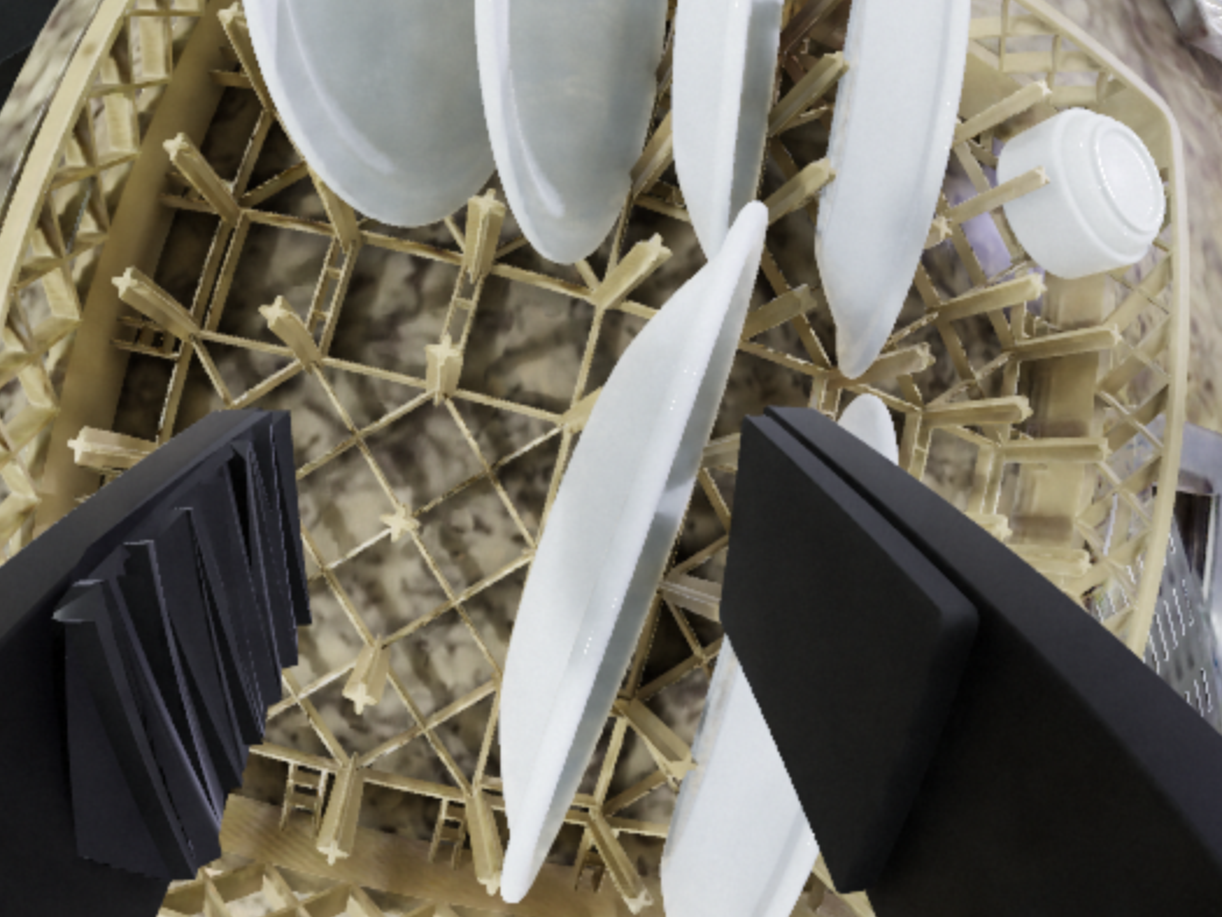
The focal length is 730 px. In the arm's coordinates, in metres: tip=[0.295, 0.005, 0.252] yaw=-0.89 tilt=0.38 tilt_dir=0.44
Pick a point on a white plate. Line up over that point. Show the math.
White plate: at (569, 578)
Spot straight below the gripper: (466, 500)
Offset right in the picture ≈ 0.014 m
Offset up in the picture ≈ -0.011 m
Picture right, in the arm's axes = (cos(yaw), sin(yaw)) = (cos(-0.89), sin(-0.89)) = (0.629, -0.777)
Picture up, in the arm's axes = (-sin(yaw), cos(yaw)) = (0.777, 0.629)
Move = offset right × picture right + offset up × picture up = 0.014 × (0.629, -0.777) + (-0.011) × (0.777, 0.629) = (0.000, -0.018) m
New position = tip + move = (0.295, 0.005) + (0.000, -0.018) = (0.295, -0.013) m
Length of the move = √(0.000² + (-0.018)²) = 0.018 m
Lined up before moving (within 0.02 m)? 0.018 < 0.02, so yes
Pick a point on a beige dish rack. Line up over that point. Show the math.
Beige dish rack: at (119, 229)
Spot straight below the gripper: (466, 500)
Offset right in the picture ≈ -0.147 m
Offset up in the picture ≈ 0.117 m
Picture right, in the arm's axes = (cos(yaw), sin(yaw)) = (cos(-0.89), sin(-0.89)) = (0.629, -0.777)
Picture up, in the arm's axes = (-sin(yaw), cos(yaw)) = (0.777, 0.629)
Move = offset right × picture right + offset up × picture up = -0.147 × (0.629, -0.777) + 0.117 × (0.777, 0.629) = (-0.002, 0.188) m
New position = tip + move = (0.295, 0.005) + (-0.002, 0.188) = (0.293, 0.193) m
Length of the move = √((-0.002)² + 0.188²) = 0.188 m
Lined up before moving (within 0.02 m)? 0.188 ≥ 0.02, so no
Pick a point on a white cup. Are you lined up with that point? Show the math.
White cup: at (1081, 159)
Spot straight below the gripper: (466, 500)
Offset right in the picture ≈ 0.272 m
Offset up in the picture ≈ 0.166 m
Picture right, in the arm's axes = (cos(yaw), sin(yaw)) = (cos(-0.89), sin(-0.89)) = (0.629, -0.777)
Picture up, in the arm's axes = (-sin(yaw), cos(yaw)) = (0.777, 0.629)
Move = offset right × picture right + offset up × picture up = 0.272 × (0.629, -0.777) + 0.166 × (0.777, 0.629) = (0.300, -0.107) m
New position = tip + move = (0.295, 0.005) + (0.300, -0.107) = (0.595, -0.102) m
Length of the move = √(0.300² + (-0.107)²) = 0.319 m
Lined up (within 0.02 m)? 0.319 ≥ 0.02, so no
